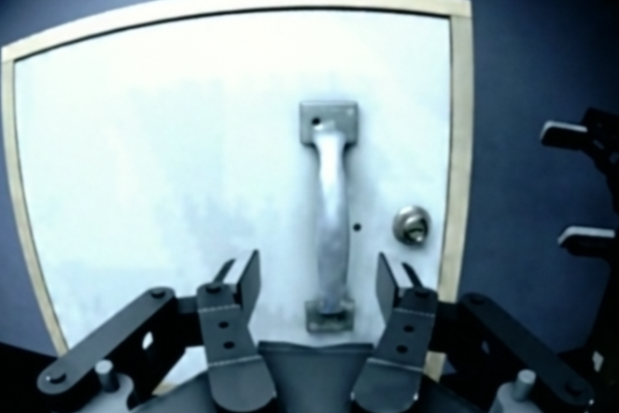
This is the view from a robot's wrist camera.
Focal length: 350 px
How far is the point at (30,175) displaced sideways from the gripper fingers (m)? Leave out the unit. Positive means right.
-0.189
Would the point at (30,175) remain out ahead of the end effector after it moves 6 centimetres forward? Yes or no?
no
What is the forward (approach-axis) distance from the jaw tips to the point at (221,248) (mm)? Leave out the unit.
37
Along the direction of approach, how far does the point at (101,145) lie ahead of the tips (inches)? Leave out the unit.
1.3
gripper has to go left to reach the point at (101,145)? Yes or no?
yes
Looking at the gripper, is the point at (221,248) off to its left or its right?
left
